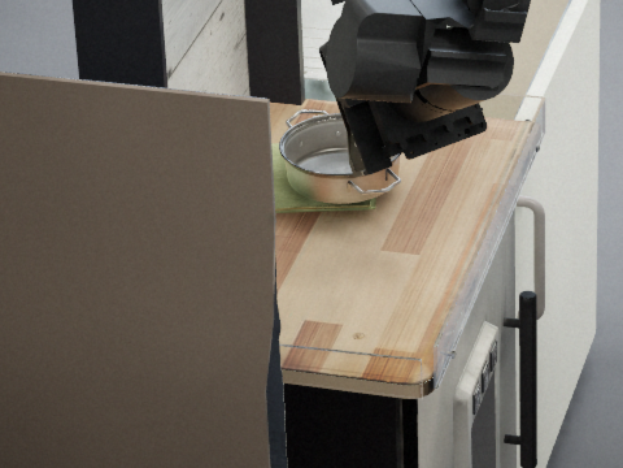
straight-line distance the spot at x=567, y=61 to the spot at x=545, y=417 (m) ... 0.35
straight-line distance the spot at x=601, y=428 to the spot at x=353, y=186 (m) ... 0.75
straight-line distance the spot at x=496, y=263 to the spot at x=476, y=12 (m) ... 0.42
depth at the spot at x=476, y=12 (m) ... 2.01
